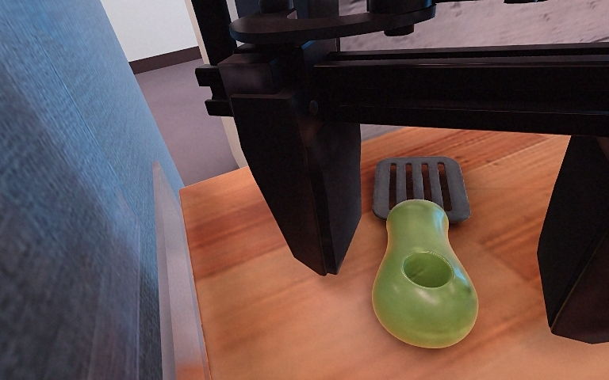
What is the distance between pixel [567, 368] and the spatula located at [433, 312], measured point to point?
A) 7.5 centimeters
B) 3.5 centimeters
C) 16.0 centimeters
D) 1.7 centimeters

B

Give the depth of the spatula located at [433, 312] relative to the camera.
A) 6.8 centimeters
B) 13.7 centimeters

A

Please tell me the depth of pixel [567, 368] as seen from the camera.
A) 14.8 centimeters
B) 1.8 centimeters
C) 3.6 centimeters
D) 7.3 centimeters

D

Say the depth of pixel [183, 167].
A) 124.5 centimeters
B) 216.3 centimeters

A

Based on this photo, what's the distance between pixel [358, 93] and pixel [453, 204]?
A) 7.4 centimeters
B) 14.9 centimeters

A

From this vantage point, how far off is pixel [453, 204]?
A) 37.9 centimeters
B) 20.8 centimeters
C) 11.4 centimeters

C

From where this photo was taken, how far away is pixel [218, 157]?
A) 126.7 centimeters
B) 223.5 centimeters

A

